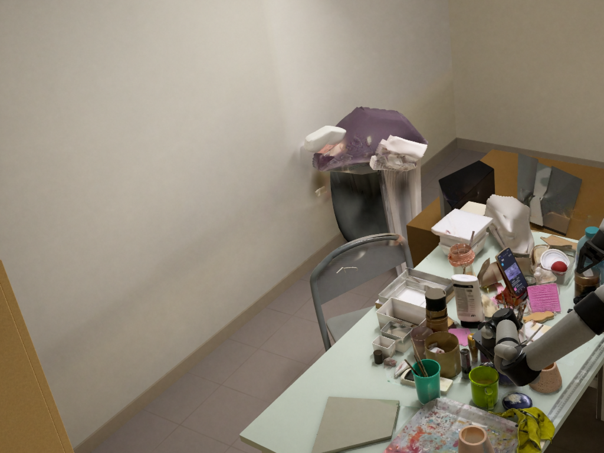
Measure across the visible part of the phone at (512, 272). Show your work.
Physical size ≈ 16.6 cm
Endpoints: (501, 250), (522, 293)
Apparent size = √((522 − 501)² + (293 − 250)²) = 48 px
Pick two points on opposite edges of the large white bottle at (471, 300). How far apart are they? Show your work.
Physical size ≈ 8.6 cm
Endpoints: (456, 303), (481, 299)
Apparent size = √((481 − 456)² + (303 − 299)²) = 25 px
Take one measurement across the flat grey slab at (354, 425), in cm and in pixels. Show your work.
Physical size ≈ 22.3 cm
Endpoints: (320, 424), (393, 428)
Apparent size = √((393 − 320)² + (428 − 424)²) = 73 px
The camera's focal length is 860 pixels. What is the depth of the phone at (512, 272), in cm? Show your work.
Distance = focal length × physical size / apparent size = 860 × 16.6 / 48 = 297.4 cm
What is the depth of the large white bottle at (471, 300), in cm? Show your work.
Distance = focal length × physical size / apparent size = 860 × 8.6 / 25 = 295.8 cm
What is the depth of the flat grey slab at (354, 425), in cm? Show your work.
Distance = focal length × physical size / apparent size = 860 × 22.3 / 73 = 262.7 cm
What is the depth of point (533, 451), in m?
2.385
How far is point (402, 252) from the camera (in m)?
3.651
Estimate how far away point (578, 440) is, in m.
3.458
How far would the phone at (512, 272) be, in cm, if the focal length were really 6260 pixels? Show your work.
Distance = focal length × physical size / apparent size = 6260 × 16.6 / 48 = 2164.9 cm
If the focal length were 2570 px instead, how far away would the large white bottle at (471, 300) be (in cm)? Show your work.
Distance = focal length × physical size / apparent size = 2570 × 8.6 / 25 = 884.1 cm
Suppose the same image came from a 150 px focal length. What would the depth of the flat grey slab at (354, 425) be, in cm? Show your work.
Distance = focal length × physical size / apparent size = 150 × 22.3 / 73 = 45.8 cm
